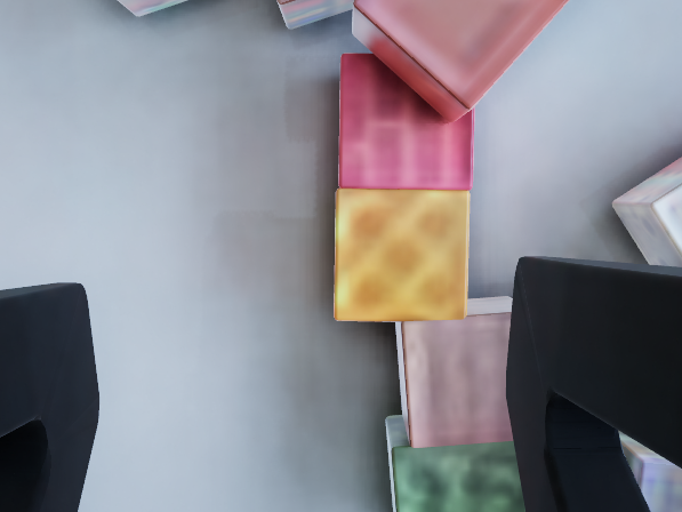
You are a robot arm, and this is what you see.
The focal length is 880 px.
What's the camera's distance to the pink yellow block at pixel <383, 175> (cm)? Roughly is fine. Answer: Around 13 centimeters.
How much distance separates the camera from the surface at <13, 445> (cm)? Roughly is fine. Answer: I'd estimate 7 centimeters.
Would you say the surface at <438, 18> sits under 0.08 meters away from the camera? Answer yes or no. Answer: no
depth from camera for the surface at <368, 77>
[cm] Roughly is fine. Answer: The surface at <368, 77> sits about 13 centimeters away.
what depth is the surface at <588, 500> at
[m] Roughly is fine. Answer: Estimated at 0.06 meters.
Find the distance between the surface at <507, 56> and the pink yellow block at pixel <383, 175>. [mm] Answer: roughly 29 millimeters
